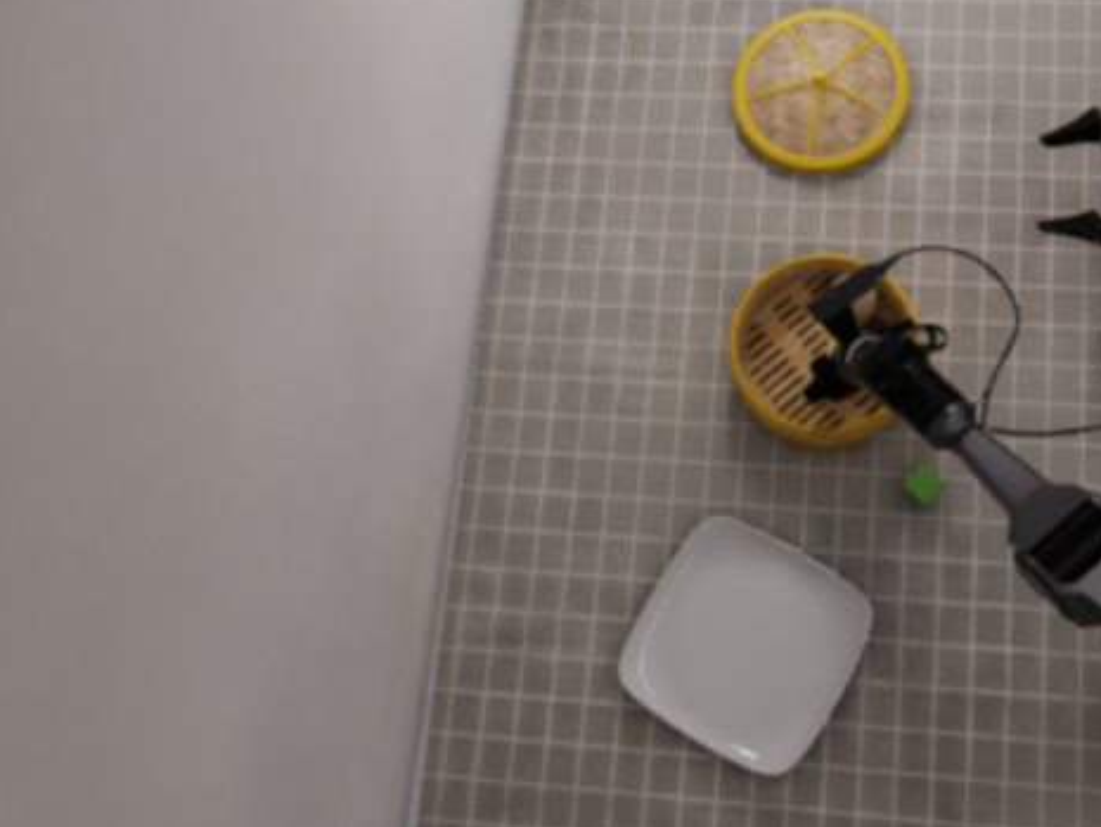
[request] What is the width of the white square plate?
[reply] 0.8 feet
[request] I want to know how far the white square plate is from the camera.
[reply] 5.3 feet
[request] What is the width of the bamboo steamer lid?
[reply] 0.7 feet
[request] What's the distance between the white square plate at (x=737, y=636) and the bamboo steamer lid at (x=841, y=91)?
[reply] 2.2 feet
